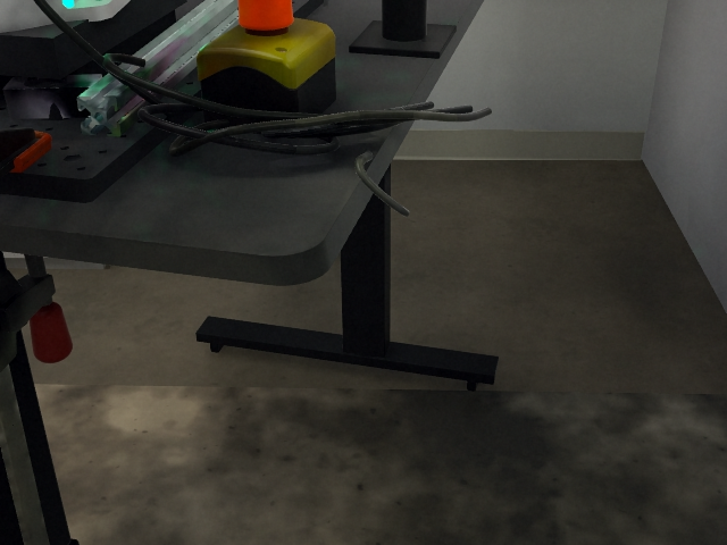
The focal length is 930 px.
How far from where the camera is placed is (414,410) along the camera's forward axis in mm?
1728

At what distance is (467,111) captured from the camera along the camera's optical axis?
63.3 centimetres

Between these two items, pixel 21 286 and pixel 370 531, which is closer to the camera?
pixel 21 286

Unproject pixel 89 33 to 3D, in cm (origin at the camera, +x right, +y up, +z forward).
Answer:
(-18.5, 16.2, 63.0)

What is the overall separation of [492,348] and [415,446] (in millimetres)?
345

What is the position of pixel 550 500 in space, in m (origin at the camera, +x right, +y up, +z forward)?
(0.306, -0.373, 1.526)

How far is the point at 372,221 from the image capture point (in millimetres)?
1627

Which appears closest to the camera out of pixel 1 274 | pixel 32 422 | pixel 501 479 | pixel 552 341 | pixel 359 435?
pixel 1 274

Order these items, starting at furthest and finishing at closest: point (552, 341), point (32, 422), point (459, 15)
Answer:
1. point (552, 341)
2. point (459, 15)
3. point (32, 422)

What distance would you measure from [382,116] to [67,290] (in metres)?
1.69

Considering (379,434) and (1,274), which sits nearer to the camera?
(1,274)

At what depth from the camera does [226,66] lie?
601 millimetres

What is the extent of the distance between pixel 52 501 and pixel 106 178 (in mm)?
351

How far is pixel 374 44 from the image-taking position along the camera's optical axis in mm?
767

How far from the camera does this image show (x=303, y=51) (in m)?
0.60

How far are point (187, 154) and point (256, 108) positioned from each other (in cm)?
5.6

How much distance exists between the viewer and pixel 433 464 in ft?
5.25

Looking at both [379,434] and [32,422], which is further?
[379,434]

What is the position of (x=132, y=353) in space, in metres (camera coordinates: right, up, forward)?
(-0.469, -0.165, 1.893)

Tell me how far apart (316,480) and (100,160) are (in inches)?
43.43

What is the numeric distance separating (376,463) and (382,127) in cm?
108.9

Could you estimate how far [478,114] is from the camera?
623 millimetres

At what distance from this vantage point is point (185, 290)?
2.10 m
